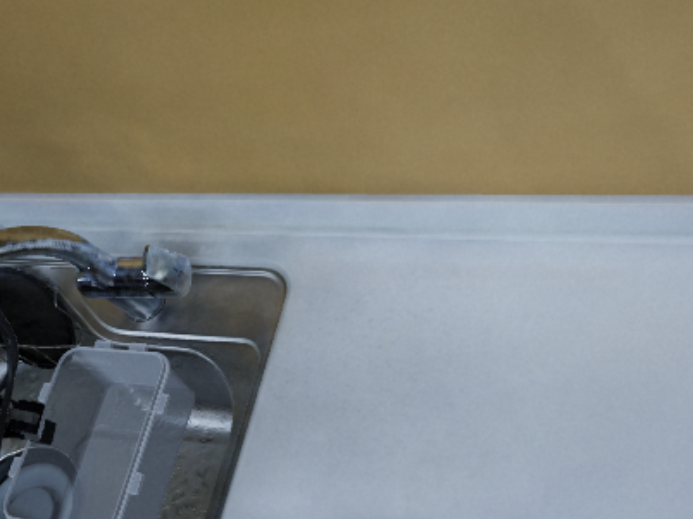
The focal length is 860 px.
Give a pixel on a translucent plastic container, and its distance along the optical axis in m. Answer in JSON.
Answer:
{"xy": [100, 481], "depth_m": 0.861}

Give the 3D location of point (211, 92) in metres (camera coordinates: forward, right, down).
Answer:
(0.849, -0.132, -0.163)

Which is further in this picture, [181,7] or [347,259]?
[347,259]

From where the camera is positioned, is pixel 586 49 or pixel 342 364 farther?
pixel 342 364

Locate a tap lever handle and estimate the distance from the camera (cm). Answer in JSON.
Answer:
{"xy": [166, 281], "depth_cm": 90.9}

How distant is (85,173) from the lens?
3.400 ft

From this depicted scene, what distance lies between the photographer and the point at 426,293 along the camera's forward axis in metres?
0.919

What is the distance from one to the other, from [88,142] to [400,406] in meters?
0.459

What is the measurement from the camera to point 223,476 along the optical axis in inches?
35.14

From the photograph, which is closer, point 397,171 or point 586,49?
point 586,49

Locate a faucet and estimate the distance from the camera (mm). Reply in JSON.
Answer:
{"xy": [123, 271], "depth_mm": 960}

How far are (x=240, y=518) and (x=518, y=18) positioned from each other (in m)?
0.531

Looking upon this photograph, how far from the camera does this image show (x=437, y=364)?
2.855 feet

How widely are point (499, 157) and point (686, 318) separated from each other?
23.5 centimetres

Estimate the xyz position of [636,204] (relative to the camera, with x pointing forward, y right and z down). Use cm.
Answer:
(83.4, 28.1, -5.3)

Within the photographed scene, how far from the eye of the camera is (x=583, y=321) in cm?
84.7

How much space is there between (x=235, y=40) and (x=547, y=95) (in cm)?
28.0

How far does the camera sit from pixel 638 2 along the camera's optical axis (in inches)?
25.33

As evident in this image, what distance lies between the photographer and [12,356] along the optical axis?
0.646m

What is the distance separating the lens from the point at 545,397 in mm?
817
